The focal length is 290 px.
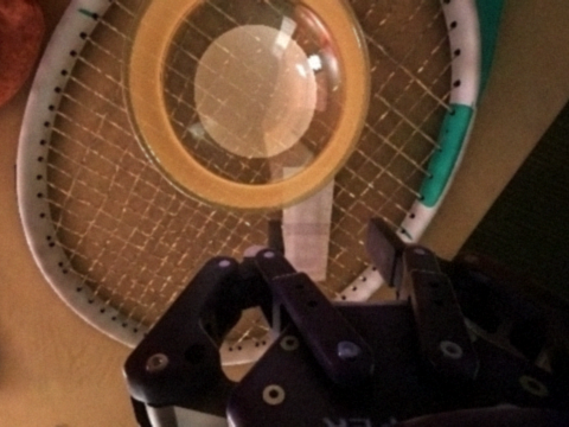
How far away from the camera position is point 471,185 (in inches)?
9.17

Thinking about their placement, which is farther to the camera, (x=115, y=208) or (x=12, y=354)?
(x=12, y=354)

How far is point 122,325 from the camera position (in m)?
0.248

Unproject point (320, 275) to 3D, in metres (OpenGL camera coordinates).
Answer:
(0.028, -0.051, -0.238)

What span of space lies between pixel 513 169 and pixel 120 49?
0.290 metres

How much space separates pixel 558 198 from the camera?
43.90 inches

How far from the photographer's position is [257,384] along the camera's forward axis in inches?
2.80

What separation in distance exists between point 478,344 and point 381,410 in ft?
0.125

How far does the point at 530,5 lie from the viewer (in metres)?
0.188

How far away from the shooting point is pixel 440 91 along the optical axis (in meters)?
0.204

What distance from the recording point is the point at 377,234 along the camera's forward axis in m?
0.155

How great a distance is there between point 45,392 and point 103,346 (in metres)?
0.098

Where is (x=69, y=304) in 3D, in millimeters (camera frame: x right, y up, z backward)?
(-173, -73, -223)

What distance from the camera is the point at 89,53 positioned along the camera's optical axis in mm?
179

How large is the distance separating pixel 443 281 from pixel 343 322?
4.2 centimetres

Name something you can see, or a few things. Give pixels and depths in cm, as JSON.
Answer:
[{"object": "tennis racket", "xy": [49, 256], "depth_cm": 21.2}]

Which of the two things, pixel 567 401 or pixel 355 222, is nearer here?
pixel 567 401

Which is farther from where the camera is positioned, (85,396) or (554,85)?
(85,396)
